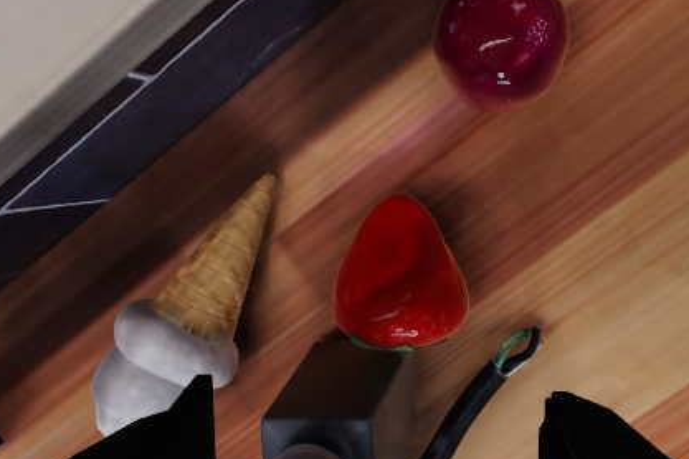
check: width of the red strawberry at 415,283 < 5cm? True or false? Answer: true
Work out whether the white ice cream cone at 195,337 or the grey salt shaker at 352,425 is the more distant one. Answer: white ice cream cone
